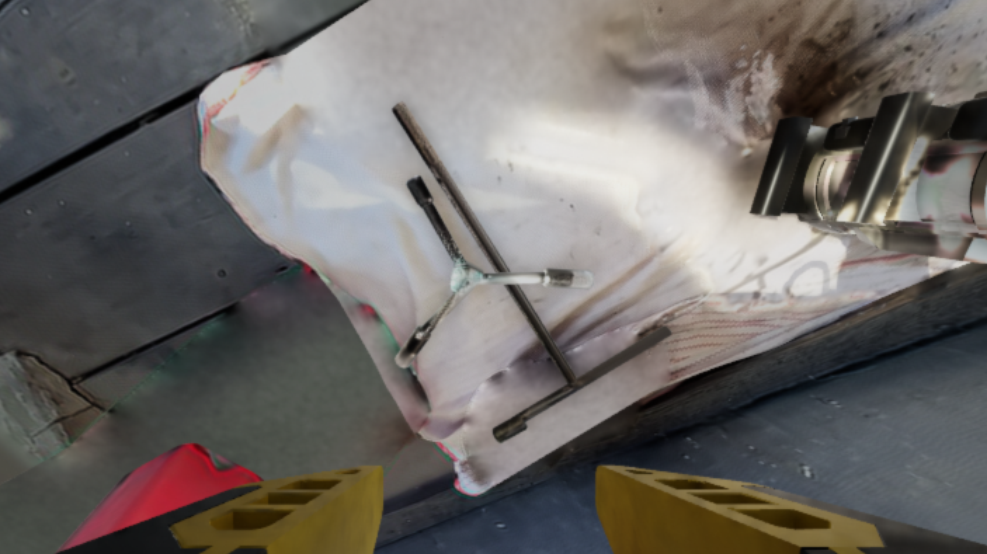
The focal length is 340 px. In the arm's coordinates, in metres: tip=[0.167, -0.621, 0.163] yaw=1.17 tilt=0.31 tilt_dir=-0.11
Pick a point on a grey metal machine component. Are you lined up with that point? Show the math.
Grey metal machine component: at (917, 199)
Where the gripper would land: (445, 270)
Error right in the picture ≈ 0.300 m
Error up in the picture ≈ 0.068 m
Picture right, in the arm's axes = (cos(yaw), sin(yaw)) = (cos(1.17), sin(1.17)) = (0.390, 0.921)
Picture up, in the arm's axes = (-sin(yaw), cos(yaw)) = (-0.921, 0.390)
Move = error right · picture right + error up · picture up = 0.300 · (0.390, 0.921) + 0.068 · (-0.921, 0.390) = (0.054, 0.303) m
Target = tip + move = (0.167, -0.621) + (0.054, 0.303) = (0.221, -0.318) m
Length of the move = √(0.054² + 0.303²) = 0.308 m
Lined up (within 0.02 m)? 0.308 ≥ 0.02, so no
